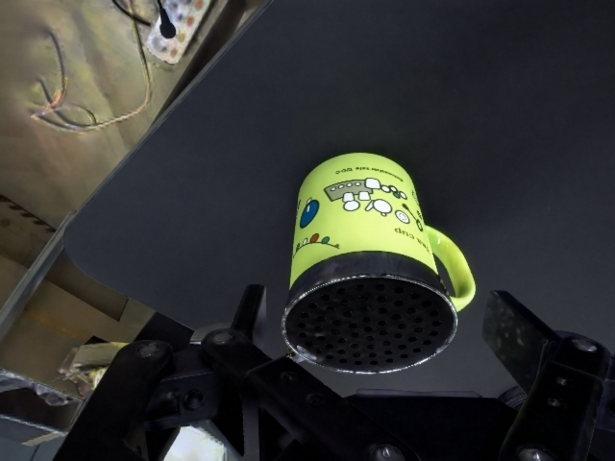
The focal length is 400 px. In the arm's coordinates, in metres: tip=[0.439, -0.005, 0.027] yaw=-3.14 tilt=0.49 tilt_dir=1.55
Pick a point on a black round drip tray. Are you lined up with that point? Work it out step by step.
Black round drip tray: pixel (351, 314)
Where the gripper would land: (367, 276)
Error right in the image ≈ -0.005 m
Error up in the image ≈ -0.032 m
Image right, in the arm's axes = (cos(yaw), sin(yaw)) = (cos(-3.14), sin(-3.14)) = (-1.000, -0.002)
Image up, in the arm's axes = (-sin(yaw), cos(yaw)) = (0.002, -1.000)
Move = error right × image right + error up × image up = -0.005 × (-1.000, -0.002) + (-0.032) × (0.002, -1.000) = (0.005, 0.032) m
New position = tip + move = (0.439, -0.005) + (0.005, 0.032) = (0.444, 0.027) m
Length of the move = √(0.005² + 0.032²) = 0.032 m
Lined up (within 0.02 m)? 0.032 ≥ 0.02, so no
